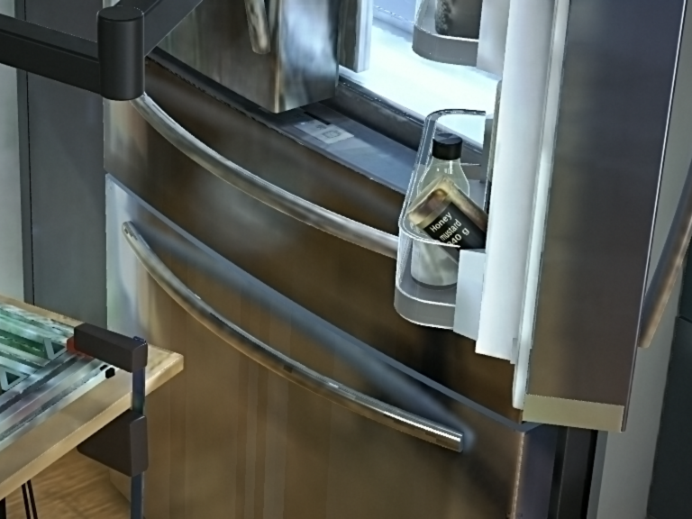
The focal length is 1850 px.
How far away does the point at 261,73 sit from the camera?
2430 millimetres

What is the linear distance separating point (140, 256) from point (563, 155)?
3.926 ft

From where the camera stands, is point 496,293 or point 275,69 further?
point 275,69

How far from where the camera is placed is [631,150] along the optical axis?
1.653 meters

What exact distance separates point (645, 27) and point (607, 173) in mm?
141

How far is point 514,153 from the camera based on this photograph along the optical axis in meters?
1.716

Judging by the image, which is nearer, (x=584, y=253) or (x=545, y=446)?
(x=584, y=253)

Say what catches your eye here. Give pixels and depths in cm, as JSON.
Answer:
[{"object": "jar", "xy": [444, 225], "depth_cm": 177.6}]

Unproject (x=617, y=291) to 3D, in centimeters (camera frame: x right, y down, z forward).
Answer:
(25.1, 3.0, 171.7)

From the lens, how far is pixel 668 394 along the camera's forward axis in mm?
2396

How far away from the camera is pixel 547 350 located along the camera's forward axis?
1755 millimetres

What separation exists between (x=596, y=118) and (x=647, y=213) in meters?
0.103

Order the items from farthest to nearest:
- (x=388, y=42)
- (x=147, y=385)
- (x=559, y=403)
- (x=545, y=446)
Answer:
(x=388, y=42) > (x=545, y=446) > (x=147, y=385) > (x=559, y=403)

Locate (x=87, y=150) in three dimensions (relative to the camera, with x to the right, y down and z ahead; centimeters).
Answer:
(-43.2, -18.2, 308.6)

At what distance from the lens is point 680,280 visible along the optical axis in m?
2.330

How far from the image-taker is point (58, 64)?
1362mm

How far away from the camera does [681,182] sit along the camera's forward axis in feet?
7.373

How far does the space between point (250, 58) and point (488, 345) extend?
2.521 feet
